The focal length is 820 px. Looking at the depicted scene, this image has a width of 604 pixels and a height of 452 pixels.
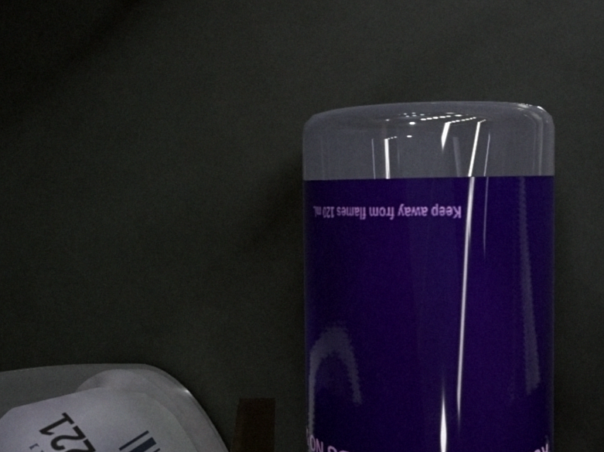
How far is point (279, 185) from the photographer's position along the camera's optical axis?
19.7 centimetres

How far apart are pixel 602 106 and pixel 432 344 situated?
0.068 metres

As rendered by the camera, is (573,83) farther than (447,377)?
Yes

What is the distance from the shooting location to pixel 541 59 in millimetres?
173

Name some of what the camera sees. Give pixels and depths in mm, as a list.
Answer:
- purple bottle (459,306): 137 mm

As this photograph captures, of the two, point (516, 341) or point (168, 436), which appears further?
point (168, 436)

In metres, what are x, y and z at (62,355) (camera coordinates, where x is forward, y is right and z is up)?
(0.225, -0.066, -0.036)

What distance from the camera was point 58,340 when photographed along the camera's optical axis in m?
0.224

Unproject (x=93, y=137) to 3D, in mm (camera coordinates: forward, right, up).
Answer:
(214, -55, 23)

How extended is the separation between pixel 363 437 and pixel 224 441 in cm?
7.6

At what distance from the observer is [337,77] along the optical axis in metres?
0.189

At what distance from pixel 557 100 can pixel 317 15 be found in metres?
0.057

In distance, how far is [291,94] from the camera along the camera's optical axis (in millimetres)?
193

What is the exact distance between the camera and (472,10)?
0.581 ft

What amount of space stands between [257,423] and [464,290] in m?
0.044

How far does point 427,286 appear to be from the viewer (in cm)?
13.7

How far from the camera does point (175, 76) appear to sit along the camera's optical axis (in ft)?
0.668
